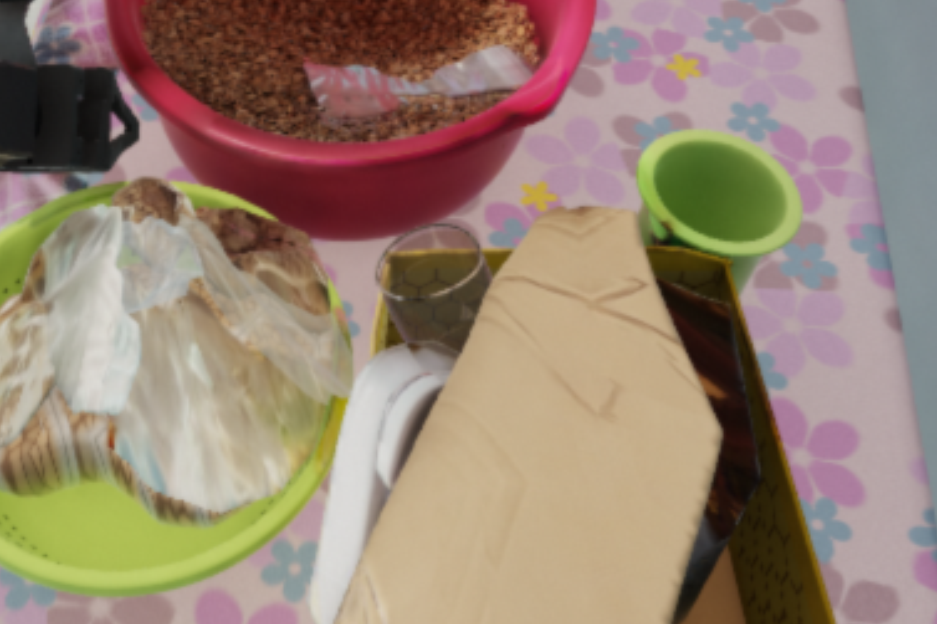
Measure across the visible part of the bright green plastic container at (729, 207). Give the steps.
Physical size ≈ 12.9 cm
Edges: (639, 161), (787, 243)
Size in the image = √((787 − 639)² + (243 − 161)²) = 169 px
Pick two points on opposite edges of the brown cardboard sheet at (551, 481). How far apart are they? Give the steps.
Physical size ≈ 19.2 cm
Edges: (418, 436), (698, 531)
Size in the image = √((698 − 418)² + (531 − 436)²) = 296 px
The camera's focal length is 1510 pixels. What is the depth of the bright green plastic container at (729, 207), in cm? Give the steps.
Distance = focal length × physical size ÷ size in the image = 1510 × 12.9 ÷ 169 = 115.3 cm
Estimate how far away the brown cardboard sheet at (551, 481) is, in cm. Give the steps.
Distance = focal length × physical size ÷ size in the image = 1510 × 19.2 ÷ 296 = 97.9 cm
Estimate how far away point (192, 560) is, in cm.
102.5
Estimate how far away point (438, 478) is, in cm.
95.4
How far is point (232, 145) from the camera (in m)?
1.174
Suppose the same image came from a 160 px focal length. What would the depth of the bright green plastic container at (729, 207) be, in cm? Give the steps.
Distance = focal length × physical size ÷ size in the image = 160 × 12.9 ÷ 169 = 12.2 cm
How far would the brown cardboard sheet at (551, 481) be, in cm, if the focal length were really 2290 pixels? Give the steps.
Distance = focal length × physical size ÷ size in the image = 2290 × 19.2 ÷ 296 = 148.5 cm
